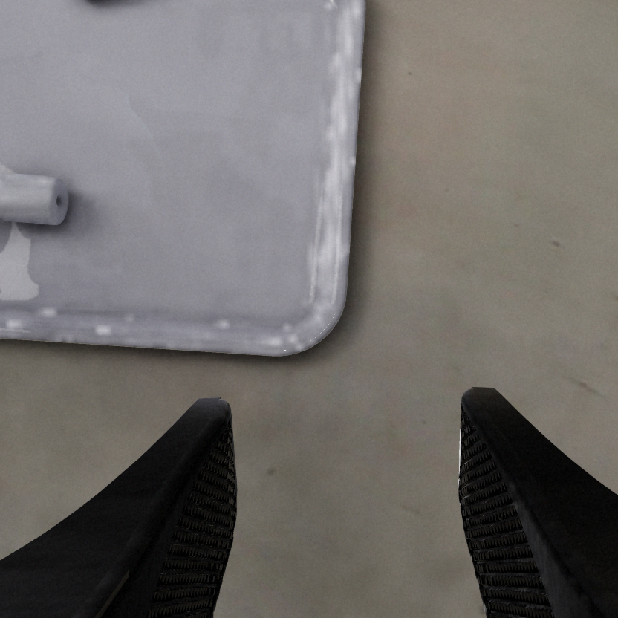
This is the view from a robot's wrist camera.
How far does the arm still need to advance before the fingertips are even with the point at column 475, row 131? 21.3 centimeters ahead.
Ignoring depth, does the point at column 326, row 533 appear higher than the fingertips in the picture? No.
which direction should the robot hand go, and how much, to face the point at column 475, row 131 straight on Translate 6.1 centimeters to the right and 1.7 centimeters up.
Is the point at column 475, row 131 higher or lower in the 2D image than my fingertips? The point at column 475, row 131 is higher in the 2D image.
